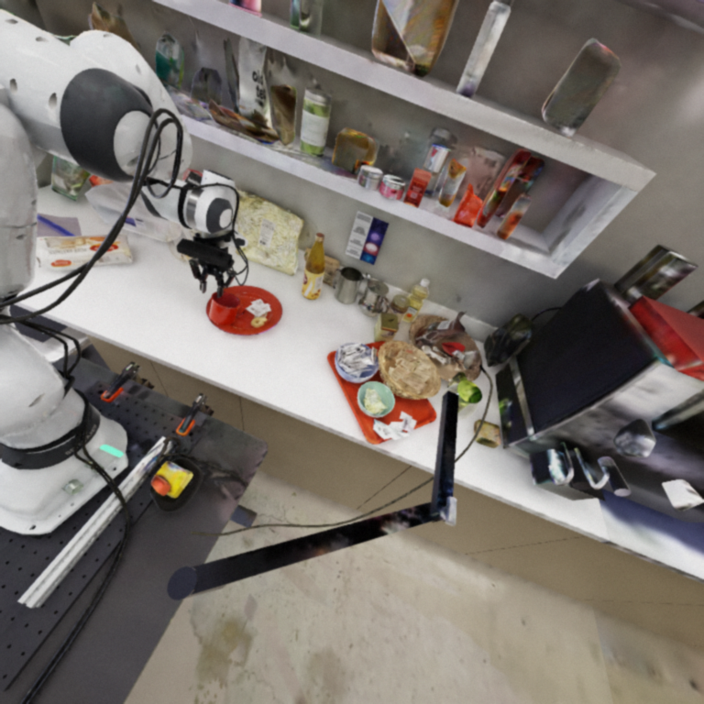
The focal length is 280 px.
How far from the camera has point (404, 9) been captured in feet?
1.839

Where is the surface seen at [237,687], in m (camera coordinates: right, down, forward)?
(-0.431, 1.270, 1.068)

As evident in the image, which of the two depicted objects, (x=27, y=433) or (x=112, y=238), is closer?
(x=112, y=238)

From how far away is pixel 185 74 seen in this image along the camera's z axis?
2.936 ft

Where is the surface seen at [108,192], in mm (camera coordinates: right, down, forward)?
(-954, -627, 1107)

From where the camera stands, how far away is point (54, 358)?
922 millimetres

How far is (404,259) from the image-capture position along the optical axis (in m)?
1.116

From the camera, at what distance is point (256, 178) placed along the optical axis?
106.0 centimetres

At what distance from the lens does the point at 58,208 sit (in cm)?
115.0

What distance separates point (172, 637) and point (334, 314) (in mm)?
1418

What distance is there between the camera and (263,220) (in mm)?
1133

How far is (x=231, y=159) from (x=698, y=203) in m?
1.437

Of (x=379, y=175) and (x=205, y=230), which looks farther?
(x=379, y=175)

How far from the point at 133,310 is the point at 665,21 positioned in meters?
1.518

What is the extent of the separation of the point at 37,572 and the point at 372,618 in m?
1.306

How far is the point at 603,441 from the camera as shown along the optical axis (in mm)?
722

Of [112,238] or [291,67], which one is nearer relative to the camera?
[112,238]

